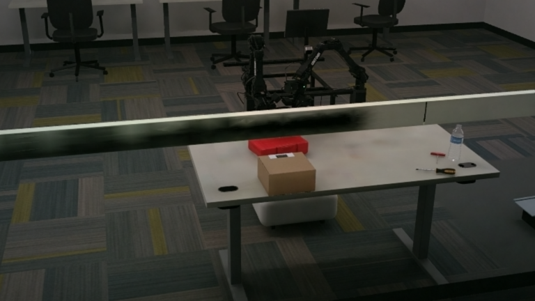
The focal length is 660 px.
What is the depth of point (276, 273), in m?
3.840
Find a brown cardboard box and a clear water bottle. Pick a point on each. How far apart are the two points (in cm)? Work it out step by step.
Brown cardboard box: pixel (275, 177), depth ~ 308.5 cm
Clear water bottle: pixel (456, 145), depth ~ 345.3 cm
Gap in the image plane ~ 96.8 cm
Depth gap = 345.3 - 308.5 = 36.8 cm
Distance = sqrt(gap in the image plane**2 + depth gap**2) = sqrt(96.8**2 + 36.8**2) = 103.6 cm
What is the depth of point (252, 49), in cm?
354.8
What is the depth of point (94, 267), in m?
3.879
